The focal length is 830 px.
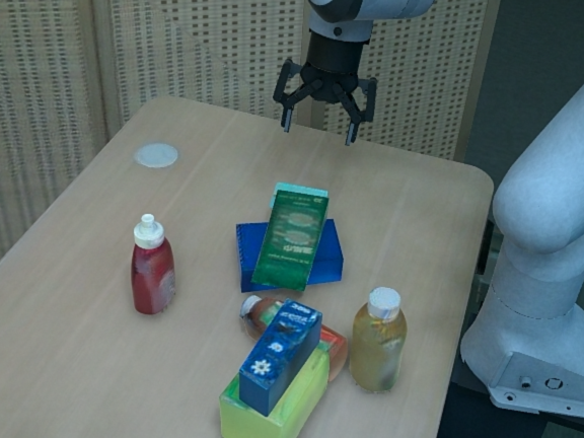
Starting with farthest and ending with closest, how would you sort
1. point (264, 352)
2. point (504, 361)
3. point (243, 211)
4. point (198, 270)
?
point (243, 211) → point (198, 270) → point (504, 361) → point (264, 352)

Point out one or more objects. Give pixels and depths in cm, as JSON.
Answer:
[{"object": "green package", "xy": [291, 251], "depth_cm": 120.2}, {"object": "yellow juice bottle", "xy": [385, 340], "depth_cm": 105.3}, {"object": "dark blue floral box", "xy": [303, 327], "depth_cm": 102.1}, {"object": "red ketchup bottle", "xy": [144, 266], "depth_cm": 114.8}, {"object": "yellow green box", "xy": [299, 404], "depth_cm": 101.9}]

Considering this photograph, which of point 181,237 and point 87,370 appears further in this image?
point 181,237

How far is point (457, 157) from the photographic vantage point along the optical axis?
7.334 ft

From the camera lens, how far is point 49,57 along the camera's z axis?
172.6cm

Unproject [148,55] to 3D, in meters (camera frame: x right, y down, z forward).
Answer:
(-0.302, -0.345, 1.760)

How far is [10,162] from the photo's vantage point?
1.89 meters

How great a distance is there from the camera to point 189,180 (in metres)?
1.45

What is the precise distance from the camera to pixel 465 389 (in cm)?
112.2

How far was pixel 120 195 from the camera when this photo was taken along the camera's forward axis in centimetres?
140.9

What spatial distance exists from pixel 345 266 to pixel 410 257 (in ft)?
0.36

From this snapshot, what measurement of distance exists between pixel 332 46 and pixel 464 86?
1.04 m

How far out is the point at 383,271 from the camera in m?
1.30

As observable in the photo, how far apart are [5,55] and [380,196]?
33.15 inches

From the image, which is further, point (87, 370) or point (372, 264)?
point (372, 264)

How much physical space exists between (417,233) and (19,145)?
96.9 centimetres

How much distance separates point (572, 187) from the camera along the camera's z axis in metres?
0.85

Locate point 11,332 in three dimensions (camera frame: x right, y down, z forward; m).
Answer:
(-0.392, 0.158, 1.175)
